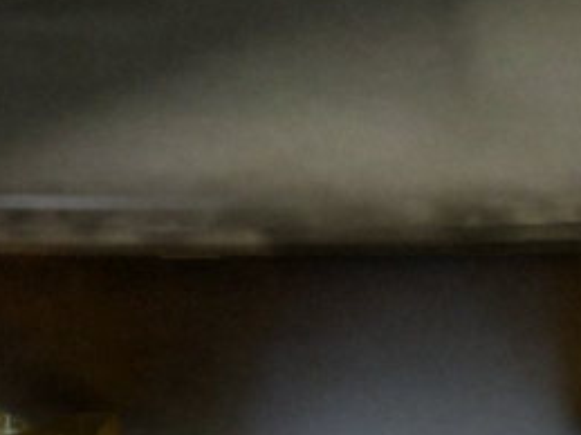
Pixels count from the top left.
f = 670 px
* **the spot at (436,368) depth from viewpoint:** 7.1 centimeters.
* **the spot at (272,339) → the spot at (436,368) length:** 1.8 centimeters.
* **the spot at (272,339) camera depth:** 6.7 centimeters.
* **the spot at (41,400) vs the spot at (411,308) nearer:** The spot at (411,308).
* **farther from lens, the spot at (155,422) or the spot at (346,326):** The spot at (155,422).
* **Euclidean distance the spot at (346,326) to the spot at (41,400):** 4.9 centimeters.
